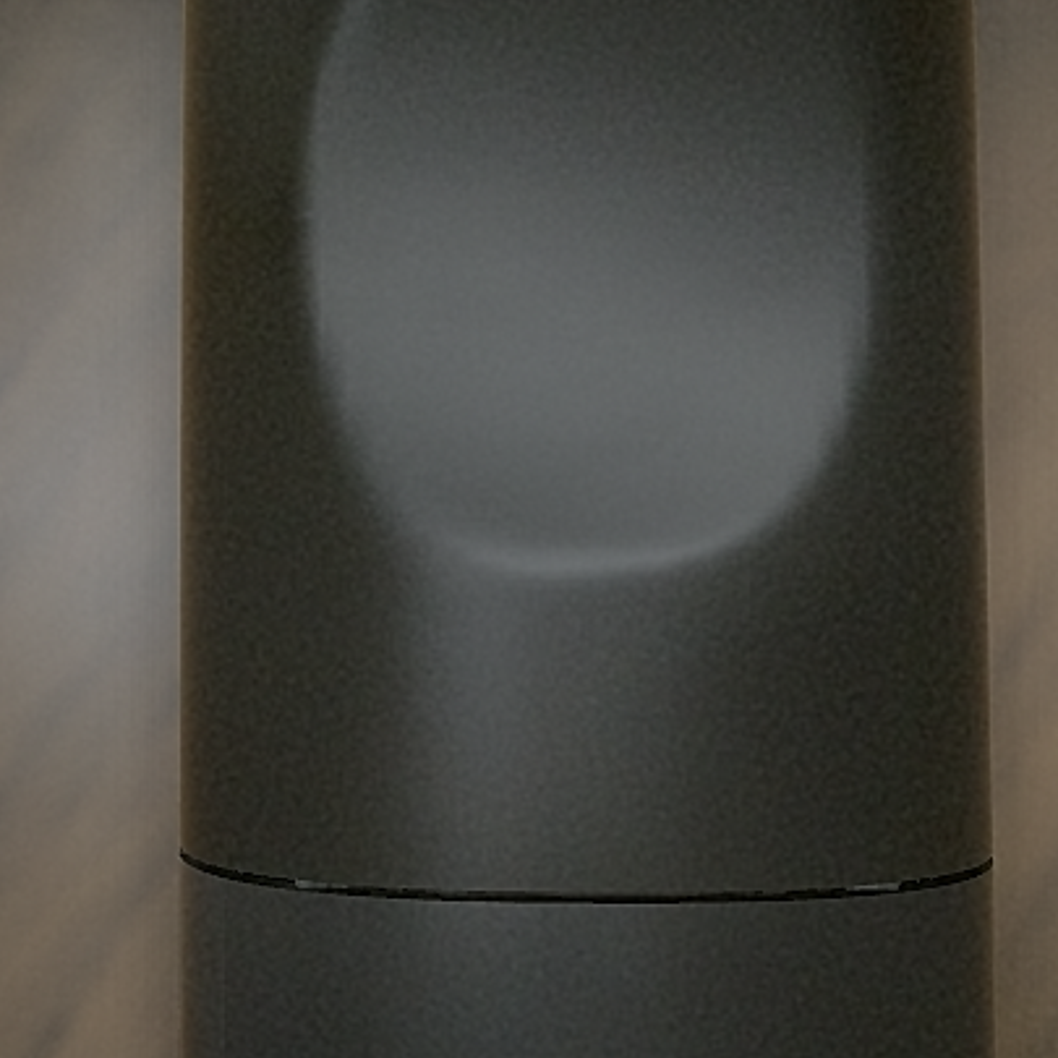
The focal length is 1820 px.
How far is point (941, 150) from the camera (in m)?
0.088
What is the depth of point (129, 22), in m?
0.107
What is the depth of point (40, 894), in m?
0.104
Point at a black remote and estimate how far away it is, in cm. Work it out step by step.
Position in the image: (489, 578)
Opposite edges: (180, 276), (982, 276)
Span in the image = 982 - 180 = 802 px
Real span: about 3.9 cm
Depth = focal length * real span / span in the image = 1820 * 3.9 / 802 = 8.9 cm
